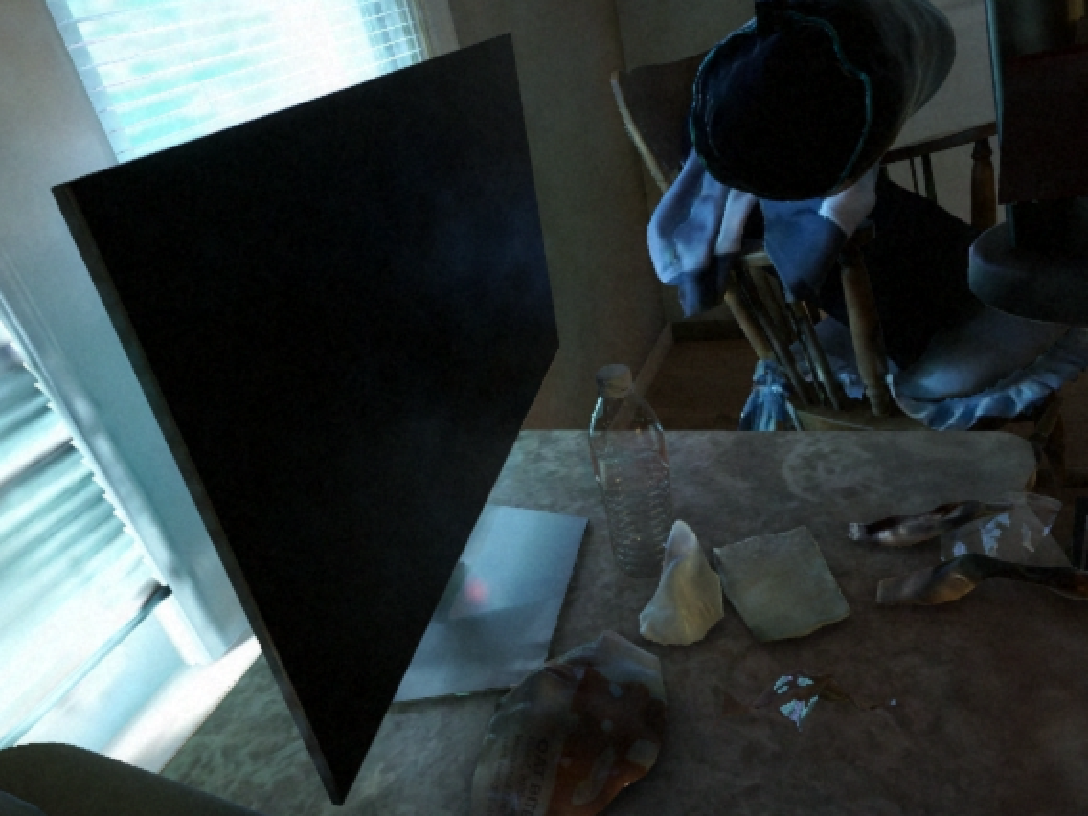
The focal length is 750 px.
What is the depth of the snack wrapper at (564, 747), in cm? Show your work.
Physical size: about 10.5 cm
Edge pixels: (513, 689), (611, 800)
Size in the image = sqrt((611 - 513)^2 + (800 - 689)^2) = 148 px
Depth = focal length * physical size / size in the image = 750 * 10.5 / 148 = 53.2 cm
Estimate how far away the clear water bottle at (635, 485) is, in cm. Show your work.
Physical size: about 5.8 cm
Edge pixels: (601, 492), (670, 479)
Size in the image = sqrt((670 - 601)^2 + (492 - 479)^2) = 70 px
Depth = focal length * physical size / size in the image = 750 * 5.8 / 70 = 62.1 cm
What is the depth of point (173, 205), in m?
0.312
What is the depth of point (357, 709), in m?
0.445
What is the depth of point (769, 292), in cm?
129.7
